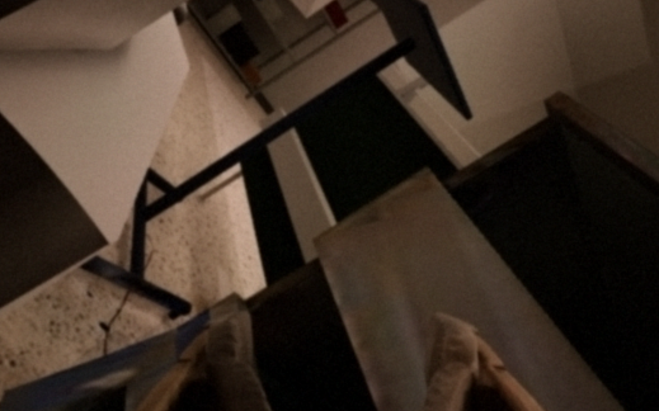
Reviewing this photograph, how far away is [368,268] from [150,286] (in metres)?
0.875

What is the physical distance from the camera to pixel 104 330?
3.509 ft

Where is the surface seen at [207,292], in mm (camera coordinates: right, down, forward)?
(-383, 273, 1619)

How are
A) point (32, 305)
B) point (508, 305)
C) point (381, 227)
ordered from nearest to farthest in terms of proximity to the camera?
point (508, 305) < point (381, 227) < point (32, 305)

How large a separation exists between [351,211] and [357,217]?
101.0cm

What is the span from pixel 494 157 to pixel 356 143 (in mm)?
1232

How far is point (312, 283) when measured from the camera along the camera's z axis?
1.707ft

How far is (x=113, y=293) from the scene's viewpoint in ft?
3.846

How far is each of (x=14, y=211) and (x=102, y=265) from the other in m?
1.140

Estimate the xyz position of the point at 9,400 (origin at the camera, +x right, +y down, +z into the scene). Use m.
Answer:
(-0.352, 0.214, 0.573)

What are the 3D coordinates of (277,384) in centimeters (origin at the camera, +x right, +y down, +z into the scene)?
(-5.4, 18.8, 54.1)

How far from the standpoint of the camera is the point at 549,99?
481 millimetres

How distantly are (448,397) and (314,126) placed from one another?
72.08 inches

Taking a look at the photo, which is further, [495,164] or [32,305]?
[32,305]

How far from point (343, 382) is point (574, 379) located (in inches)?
14.43

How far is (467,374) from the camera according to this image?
0.132m

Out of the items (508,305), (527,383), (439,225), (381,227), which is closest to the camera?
(527,383)

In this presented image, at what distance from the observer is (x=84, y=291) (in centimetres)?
108.5

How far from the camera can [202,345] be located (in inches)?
5.87

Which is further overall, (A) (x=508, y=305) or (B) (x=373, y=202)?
(B) (x=373, y=202)

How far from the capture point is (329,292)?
0.535 metres

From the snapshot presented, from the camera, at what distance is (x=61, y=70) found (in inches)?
0.80

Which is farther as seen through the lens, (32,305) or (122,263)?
(122,263)
